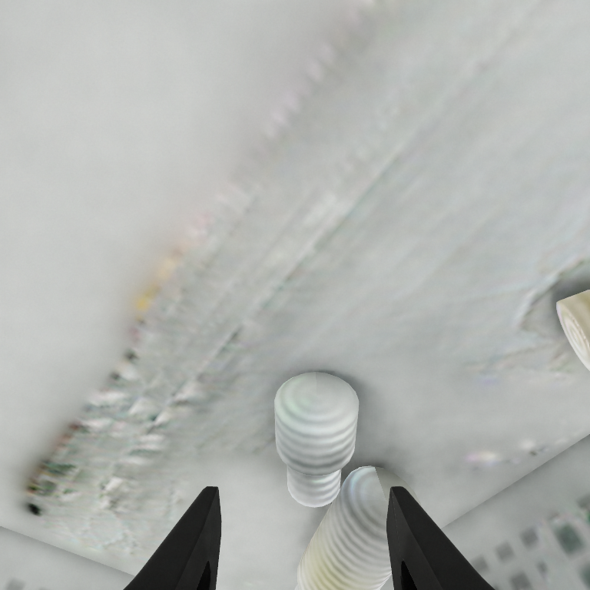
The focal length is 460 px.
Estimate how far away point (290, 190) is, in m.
0.110
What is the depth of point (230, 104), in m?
0.100
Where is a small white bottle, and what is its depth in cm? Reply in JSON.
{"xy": [301, 438], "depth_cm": 12.3}
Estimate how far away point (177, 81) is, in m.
0.098
